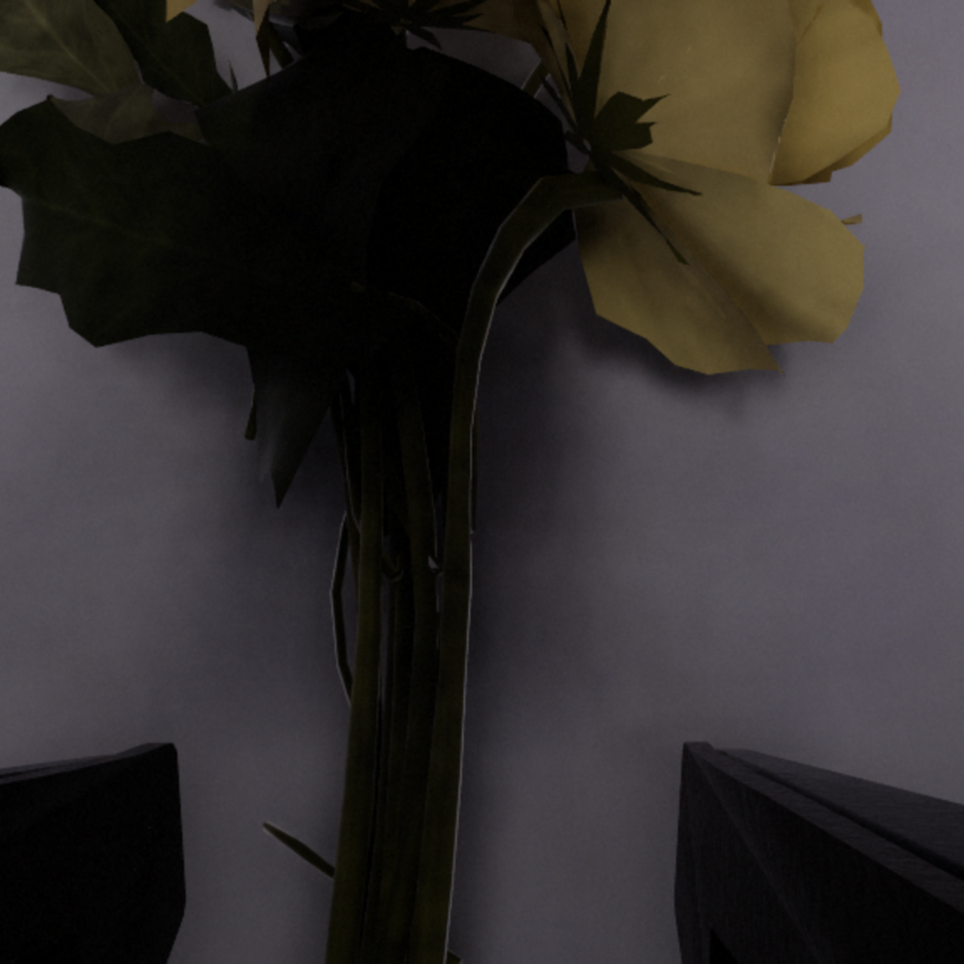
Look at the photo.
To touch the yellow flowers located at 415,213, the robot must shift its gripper 8 millimetres left, 52 millimetres up and 49 millimetres forward.
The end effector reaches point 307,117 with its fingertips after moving 23 millimetres left, 65 millimetres up and 59 millimetres forward.
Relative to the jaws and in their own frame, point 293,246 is 19 millimetres left, 47 millimetres up and 38 millimetres forward.
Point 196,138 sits 130 millimetres from the camera.
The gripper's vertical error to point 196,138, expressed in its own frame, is 66 millimetres up.
